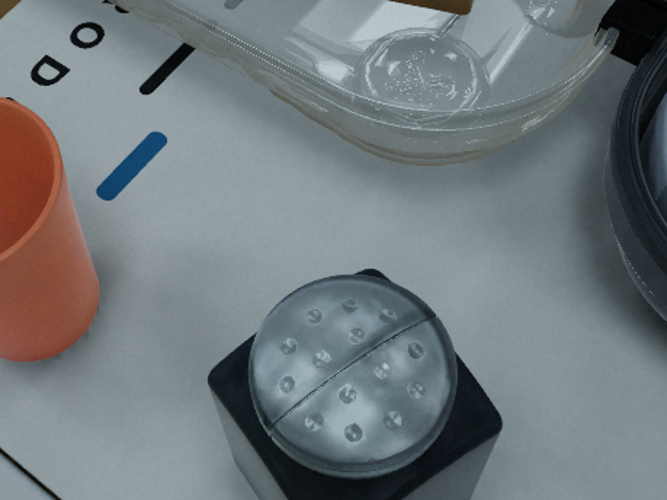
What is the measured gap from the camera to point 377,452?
12.9cm

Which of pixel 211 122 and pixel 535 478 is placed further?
pixel 211 122

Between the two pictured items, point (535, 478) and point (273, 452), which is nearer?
point (273, 452)

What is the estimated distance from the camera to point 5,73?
241mm

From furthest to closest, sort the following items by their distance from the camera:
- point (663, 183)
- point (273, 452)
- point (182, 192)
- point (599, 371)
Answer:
point (182, 192) > point (599, 371) > point (663, 183) > point (273, 452)

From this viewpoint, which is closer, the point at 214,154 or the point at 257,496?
the point at 257,496

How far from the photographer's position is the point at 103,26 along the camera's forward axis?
0.814ft

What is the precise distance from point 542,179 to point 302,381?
11.3 cm

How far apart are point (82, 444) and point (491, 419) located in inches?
3.73

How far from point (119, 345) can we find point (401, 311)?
0.089 m

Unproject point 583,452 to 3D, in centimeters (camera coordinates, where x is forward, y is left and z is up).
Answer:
(19.3, -5.2, -4.2)

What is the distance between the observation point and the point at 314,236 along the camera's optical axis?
0.217 meters

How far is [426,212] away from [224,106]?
0.060 meters

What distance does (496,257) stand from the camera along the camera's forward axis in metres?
0.214

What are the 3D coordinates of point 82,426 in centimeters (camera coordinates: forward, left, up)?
(19.5, 5.4, -3.8)

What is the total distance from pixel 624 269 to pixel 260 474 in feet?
0.341

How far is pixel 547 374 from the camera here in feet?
0.659

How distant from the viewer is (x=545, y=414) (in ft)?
0.645

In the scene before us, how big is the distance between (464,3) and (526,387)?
0.100 metres

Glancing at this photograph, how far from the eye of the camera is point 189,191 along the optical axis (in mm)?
223

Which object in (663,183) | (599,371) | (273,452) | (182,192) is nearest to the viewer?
(273,452)

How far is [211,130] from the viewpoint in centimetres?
23.2

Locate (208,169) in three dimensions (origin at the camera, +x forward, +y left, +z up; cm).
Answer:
(22.6, 3.1, 2.0)
